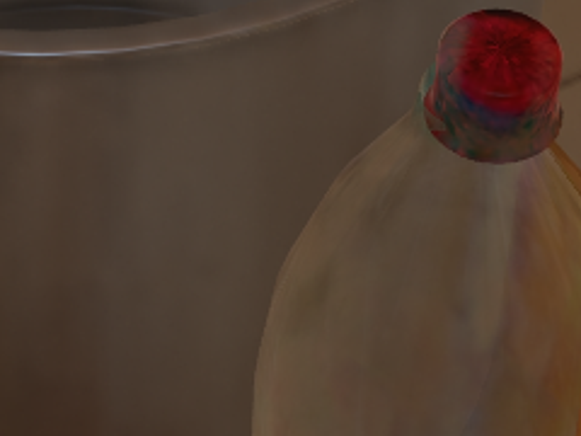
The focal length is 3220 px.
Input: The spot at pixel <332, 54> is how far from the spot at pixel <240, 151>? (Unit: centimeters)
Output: 3.8 centimeters
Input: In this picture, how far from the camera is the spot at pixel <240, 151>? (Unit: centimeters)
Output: 88.6 centimeters
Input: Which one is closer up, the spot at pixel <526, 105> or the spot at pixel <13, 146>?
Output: the spot at pixel <526, 105>
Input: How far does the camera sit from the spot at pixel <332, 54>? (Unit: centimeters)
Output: 87.5 centimeters
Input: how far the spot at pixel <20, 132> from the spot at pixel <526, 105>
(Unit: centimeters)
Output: 16.8 centimeters
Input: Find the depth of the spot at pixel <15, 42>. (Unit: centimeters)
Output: 83.2 centimeters
